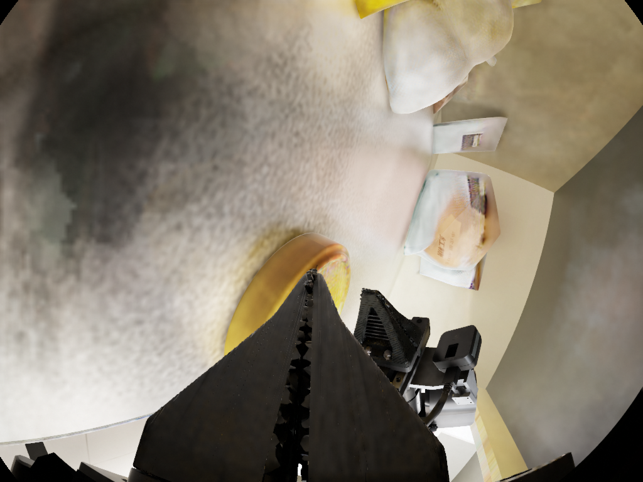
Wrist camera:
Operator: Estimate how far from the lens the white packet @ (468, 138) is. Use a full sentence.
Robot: In camera coordinates, the white packet @ (468, 138) has a depth of 42.5 cm.
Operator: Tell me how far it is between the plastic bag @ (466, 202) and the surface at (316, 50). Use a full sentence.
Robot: Between the plastic bag @ (466, 202) and the surface at (316, 50), the distance is 44.2 cm.
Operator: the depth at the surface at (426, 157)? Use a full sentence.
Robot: The surface at (426, 157) lies at roughly 44.8 cm from the camera.
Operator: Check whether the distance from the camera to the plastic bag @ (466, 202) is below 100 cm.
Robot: yep
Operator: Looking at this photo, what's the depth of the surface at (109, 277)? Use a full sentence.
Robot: Measured from the camera, the surface at (109, 277) is 6.2 cm away.
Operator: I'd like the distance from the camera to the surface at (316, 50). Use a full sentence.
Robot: The range from the camera to the surface at (316, 50) is 10.3 cm.
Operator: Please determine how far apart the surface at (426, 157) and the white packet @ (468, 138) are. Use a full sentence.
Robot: The direct distance between the surface at (426, 157) and the white packet @ (468, 138) works out to 9.6 cm.
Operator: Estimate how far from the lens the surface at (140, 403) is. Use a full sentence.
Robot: The surface at (140, 403) appears at a camera distance of 8.3 cm.
